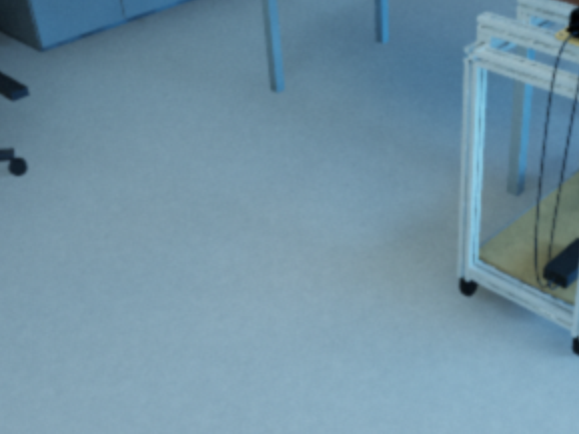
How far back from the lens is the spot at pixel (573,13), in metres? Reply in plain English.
Its depth is about 1.64 metres.
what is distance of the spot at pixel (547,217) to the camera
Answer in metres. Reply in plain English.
About 2.28 metres.
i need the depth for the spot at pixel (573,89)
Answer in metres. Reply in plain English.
It's 1.67 metres away.
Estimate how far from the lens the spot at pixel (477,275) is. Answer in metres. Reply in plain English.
Estimated at 2.15 metres.
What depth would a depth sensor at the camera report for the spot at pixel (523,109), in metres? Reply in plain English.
Depth: 2.43 metres.
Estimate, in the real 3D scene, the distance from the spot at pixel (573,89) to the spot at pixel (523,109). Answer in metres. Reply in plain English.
About 0.76 metres.
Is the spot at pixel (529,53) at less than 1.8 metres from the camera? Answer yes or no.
no
